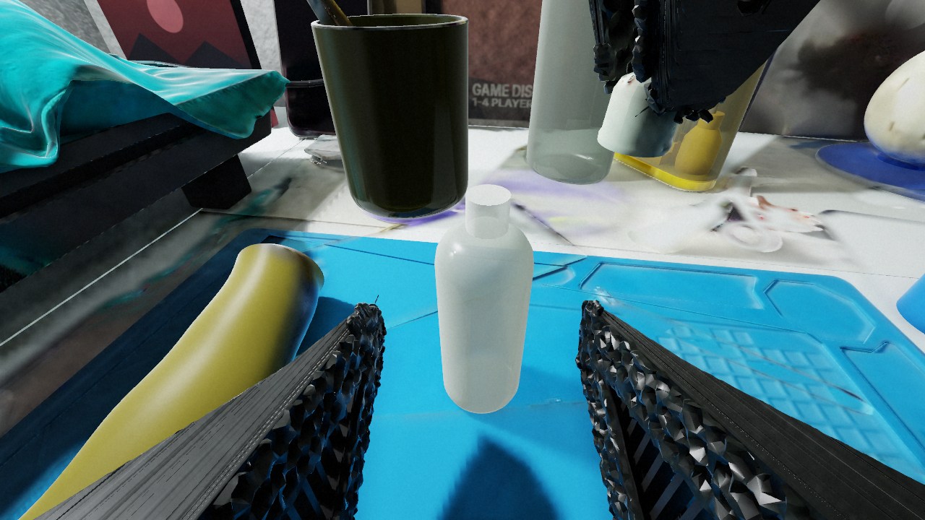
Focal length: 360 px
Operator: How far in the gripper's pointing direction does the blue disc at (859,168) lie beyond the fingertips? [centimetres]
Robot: About 18.6 cm
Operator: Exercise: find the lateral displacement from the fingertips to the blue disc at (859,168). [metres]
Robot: Right: 0.291 m
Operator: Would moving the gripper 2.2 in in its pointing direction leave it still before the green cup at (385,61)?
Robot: Yes
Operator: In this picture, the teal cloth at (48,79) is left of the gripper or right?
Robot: Left
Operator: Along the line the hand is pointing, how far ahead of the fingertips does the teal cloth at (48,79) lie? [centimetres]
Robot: About 6.7 cm
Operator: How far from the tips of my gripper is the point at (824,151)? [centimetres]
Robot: About 36.7 cm
